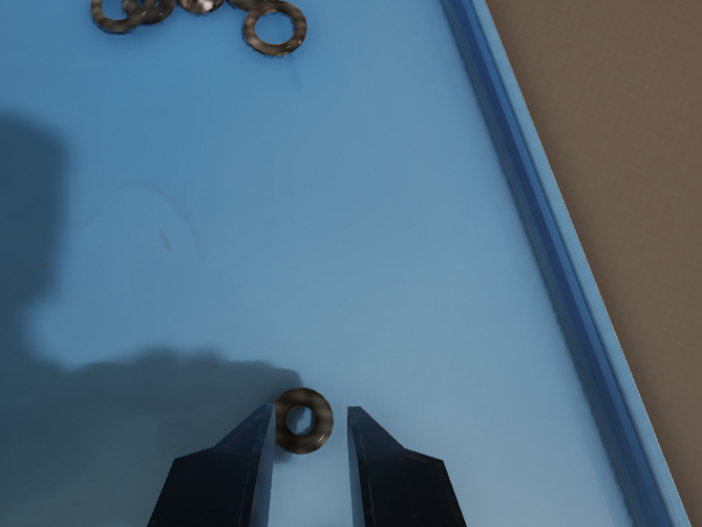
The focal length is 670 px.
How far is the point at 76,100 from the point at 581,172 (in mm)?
134

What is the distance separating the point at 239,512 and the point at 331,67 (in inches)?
5.05

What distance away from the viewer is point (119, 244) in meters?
0.16

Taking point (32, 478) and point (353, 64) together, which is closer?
point (32, 478)

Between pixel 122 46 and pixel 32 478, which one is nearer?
pixel 32 478

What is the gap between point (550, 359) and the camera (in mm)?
160

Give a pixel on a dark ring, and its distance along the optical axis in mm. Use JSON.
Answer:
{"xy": [267, 7], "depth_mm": 182}

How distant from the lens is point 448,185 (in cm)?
17.2

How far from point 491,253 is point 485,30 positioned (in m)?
0.06

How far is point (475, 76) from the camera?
0.18 metres

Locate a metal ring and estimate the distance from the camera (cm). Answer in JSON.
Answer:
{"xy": [305, 398], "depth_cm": 15.1}

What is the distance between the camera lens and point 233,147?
0.564ft

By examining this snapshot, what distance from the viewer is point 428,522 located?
0.275ft

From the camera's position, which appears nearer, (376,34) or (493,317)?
(493,317)

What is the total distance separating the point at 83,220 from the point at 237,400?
0.195 ft

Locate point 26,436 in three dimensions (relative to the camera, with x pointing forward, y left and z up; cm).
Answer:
(14.8, 7.3, -3.9)

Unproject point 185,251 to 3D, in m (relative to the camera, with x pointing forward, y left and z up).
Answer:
(0.163, 0.041, 0.003)

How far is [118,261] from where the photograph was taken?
161mm

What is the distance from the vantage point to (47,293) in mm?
158
